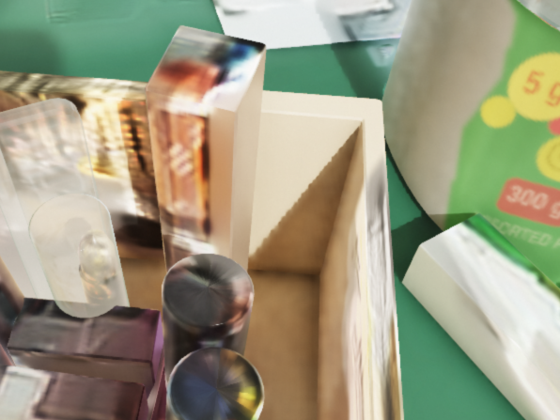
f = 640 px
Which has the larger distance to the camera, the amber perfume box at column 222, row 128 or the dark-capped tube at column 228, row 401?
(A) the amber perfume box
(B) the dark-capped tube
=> (A) the amber perfume box
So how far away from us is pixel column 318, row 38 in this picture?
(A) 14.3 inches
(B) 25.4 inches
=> (A) 14.3 inches
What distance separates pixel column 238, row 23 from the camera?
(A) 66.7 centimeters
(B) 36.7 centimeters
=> (B) 36.7 centimeters
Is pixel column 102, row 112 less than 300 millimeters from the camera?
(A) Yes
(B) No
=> (A) Yes
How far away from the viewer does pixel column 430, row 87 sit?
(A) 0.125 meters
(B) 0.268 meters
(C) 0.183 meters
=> (B) 0.268 meters
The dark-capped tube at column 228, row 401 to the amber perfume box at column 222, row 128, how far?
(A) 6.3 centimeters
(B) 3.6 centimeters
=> (A) 6.3 centimeters
